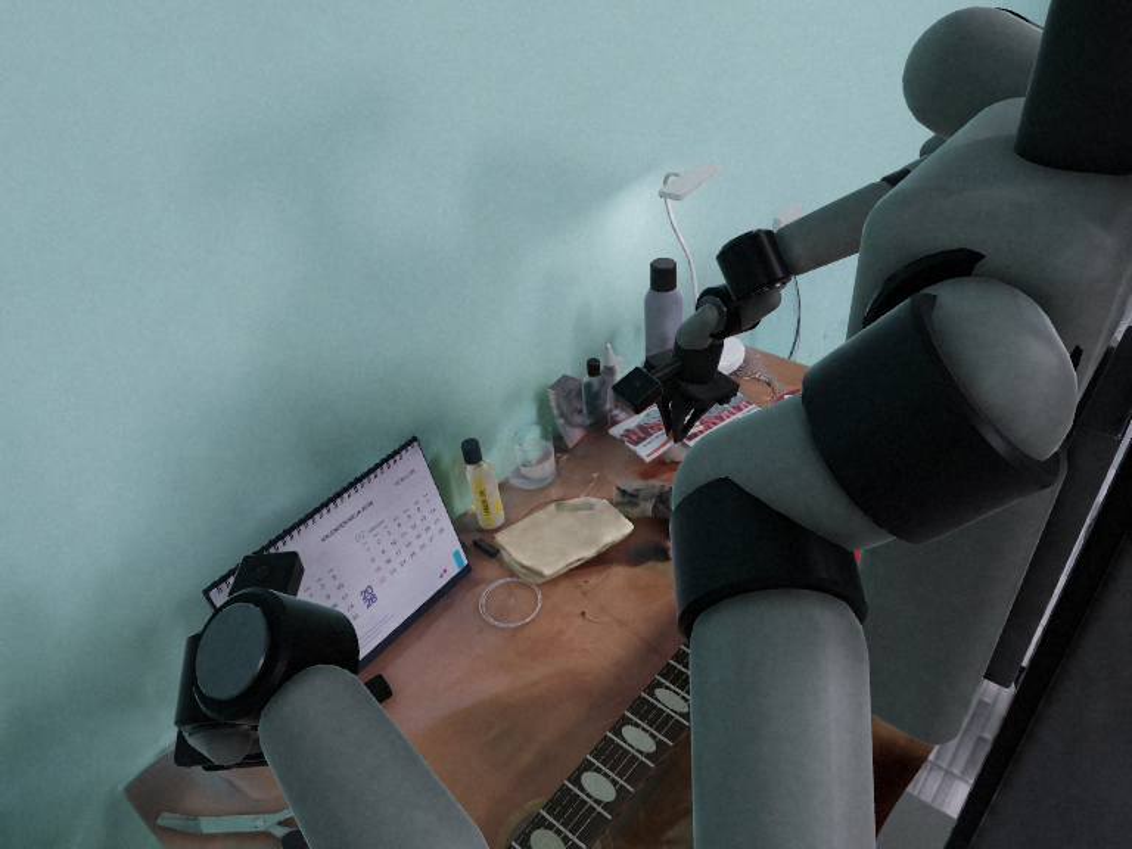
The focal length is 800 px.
Input: For the red electric guitar at (566,809) and the scissors, whose distance to the camera is larger?
a. the red electric guitar
b. the scissors
Output: b.
Input: Longest side of the beige cloth — how long?
a. 25 millimetres
b. 152 millimetres
c. 46 millimetres
d. 83 millimetres
Output: b.
Input: which is nearer, the clear cup or the beige cloth
a. the beige cloth
b. the clear cup
Output: a.
Input: Calculate the distance from the beige cloth at (535,557) to the black-capped bottle at (599,416).
a. 137 millimetres
b. 251 millimetres
Output: b.
Input: For this image, determine the depth of the black-capped bottle at (599,416).
a. 1898 millimetres
b. 1091 millimetres
Output: b.
